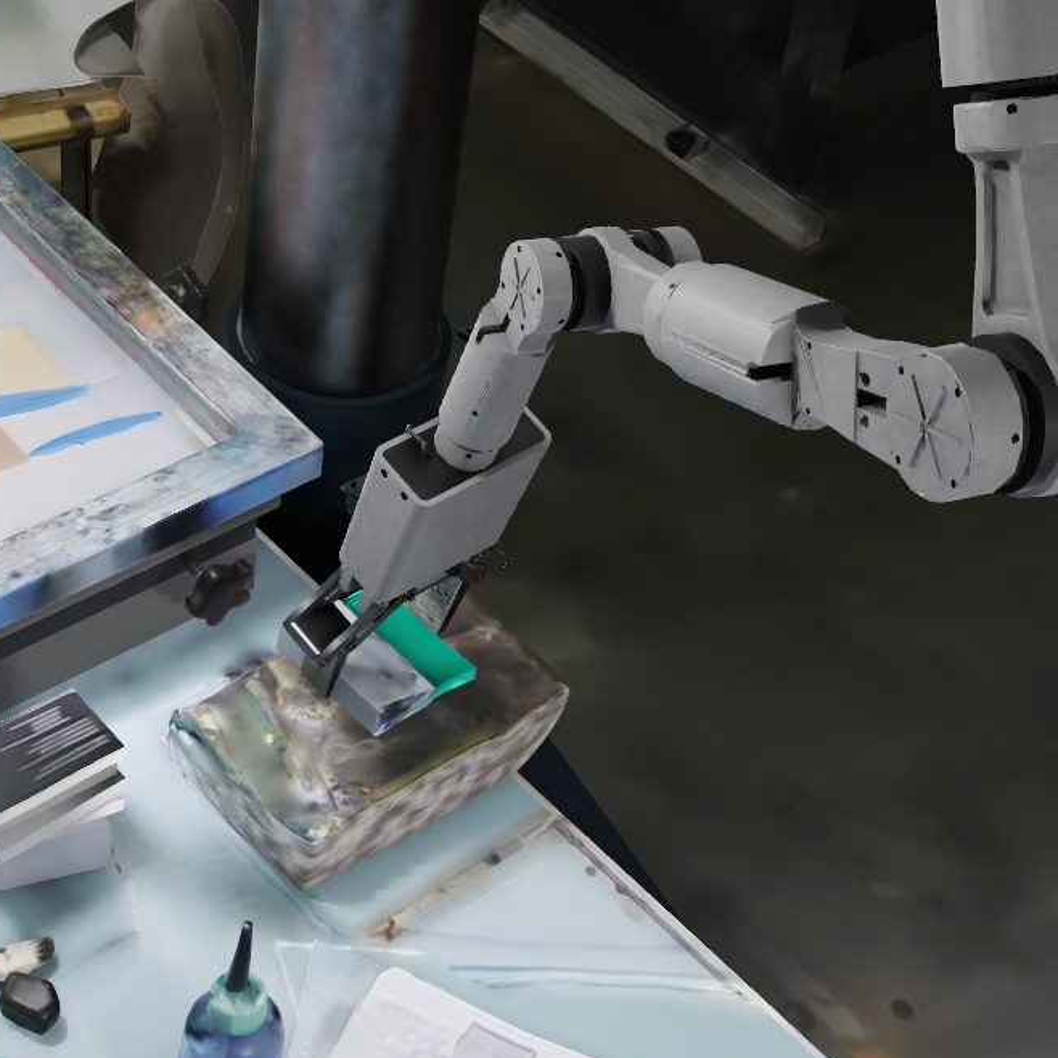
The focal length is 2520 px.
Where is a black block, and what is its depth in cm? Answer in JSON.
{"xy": [37, 1010], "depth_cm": 137.5}
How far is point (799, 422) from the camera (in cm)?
109.2
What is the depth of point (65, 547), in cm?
147.7
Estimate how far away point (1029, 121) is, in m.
0.976
